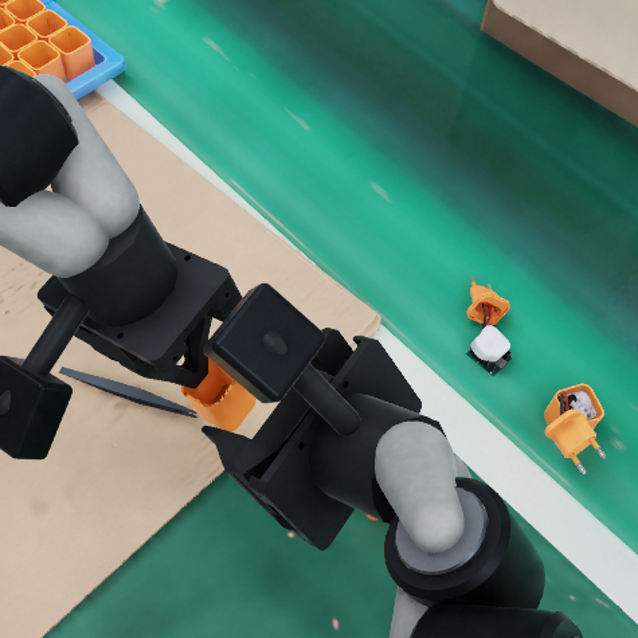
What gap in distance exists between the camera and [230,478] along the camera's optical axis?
25.92 inches

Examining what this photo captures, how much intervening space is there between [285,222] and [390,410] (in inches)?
15.31

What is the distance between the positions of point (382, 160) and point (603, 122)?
237 mm

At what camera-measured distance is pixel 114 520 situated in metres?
0.633

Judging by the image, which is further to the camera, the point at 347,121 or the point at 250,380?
the point at 347,121

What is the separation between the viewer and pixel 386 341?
728mm

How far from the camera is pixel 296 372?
15.96 inches

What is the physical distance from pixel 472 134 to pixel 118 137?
1.125 feet

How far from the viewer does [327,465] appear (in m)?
0.438

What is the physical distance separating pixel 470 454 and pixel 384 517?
26.7 centimetres

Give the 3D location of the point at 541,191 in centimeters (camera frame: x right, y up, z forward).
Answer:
(21.3, 12.2, 83.3)

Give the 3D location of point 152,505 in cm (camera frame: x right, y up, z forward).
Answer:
(-12.2, -13.7, 64.0)

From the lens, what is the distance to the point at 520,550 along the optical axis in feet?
1.197

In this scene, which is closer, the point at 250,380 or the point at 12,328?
the point at 250,380

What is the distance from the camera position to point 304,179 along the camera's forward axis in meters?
0.824

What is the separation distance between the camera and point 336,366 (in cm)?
49.0
